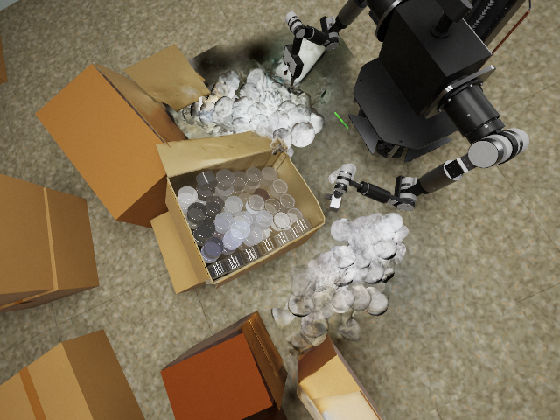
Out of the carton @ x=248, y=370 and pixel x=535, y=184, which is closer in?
The carton @ x=248, y=370.
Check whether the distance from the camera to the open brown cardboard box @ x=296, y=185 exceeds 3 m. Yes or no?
No.
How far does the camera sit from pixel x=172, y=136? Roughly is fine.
1.5 m.
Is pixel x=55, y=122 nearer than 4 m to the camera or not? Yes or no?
Yes.
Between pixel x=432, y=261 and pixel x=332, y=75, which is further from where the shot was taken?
Pixel x=332, y=75.
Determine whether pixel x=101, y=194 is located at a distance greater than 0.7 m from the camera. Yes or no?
Yes.
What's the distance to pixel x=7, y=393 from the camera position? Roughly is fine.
1.3 m.
